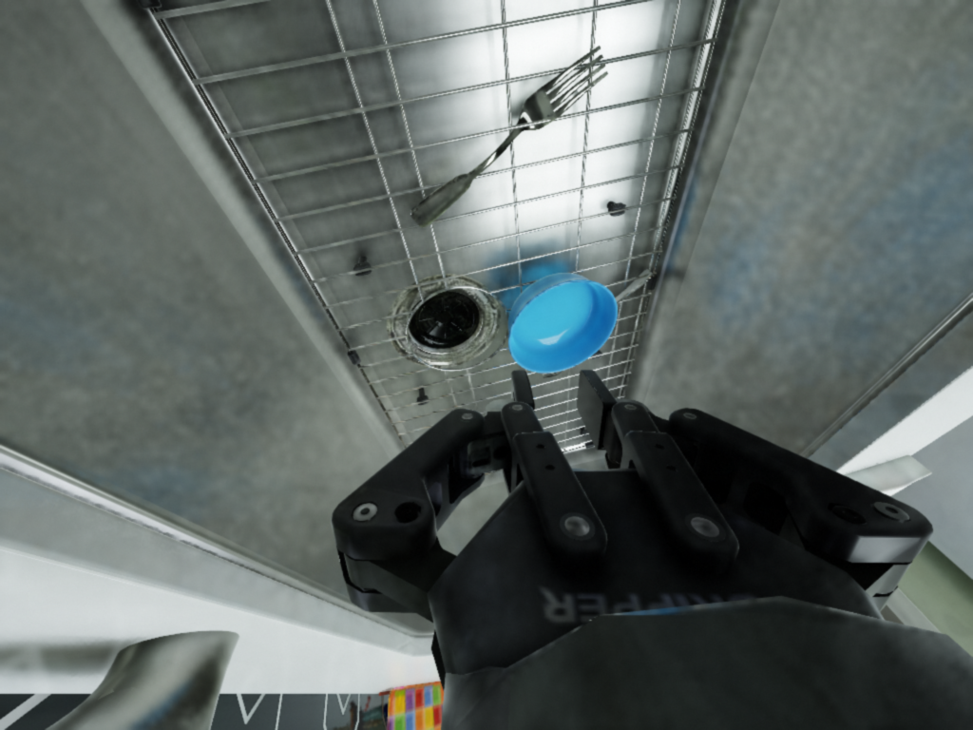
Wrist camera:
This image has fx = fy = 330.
[INFO] lateral gap from the gripper to the sink grid rack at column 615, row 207: 0.084 m to the right
[INFO] the blue bowl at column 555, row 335 left or right of hand: right
[INFO] distance from fingertips to the fork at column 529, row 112: 0.212 m
[INFO] distance camera to the blue bowl: 0.396 m
[INFO] gripper nearer the point at column 136, row 174 vs the point at column 239, row 32: the point at column 136, row 174
[INFO] distance from fingertips to the point at column 794, row 141: 0.252 m
[INFO] EE-frame vertical error the sink grid rack: 0.093 m up
